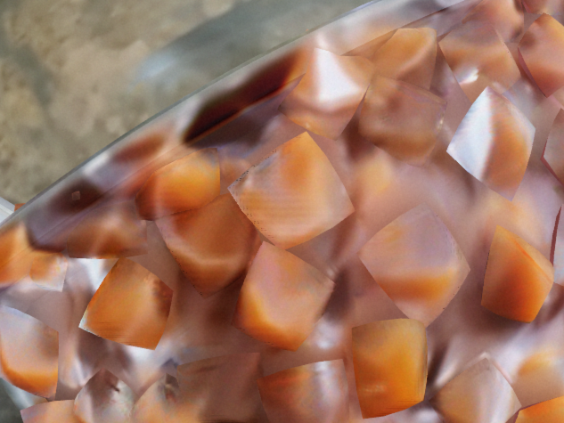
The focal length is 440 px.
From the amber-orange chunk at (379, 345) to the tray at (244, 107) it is 7.0cm.
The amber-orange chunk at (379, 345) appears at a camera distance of 10.3cm.
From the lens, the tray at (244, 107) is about 11.6cm away.
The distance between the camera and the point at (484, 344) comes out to 11.5cm.
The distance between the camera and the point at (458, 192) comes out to 12.4cm.
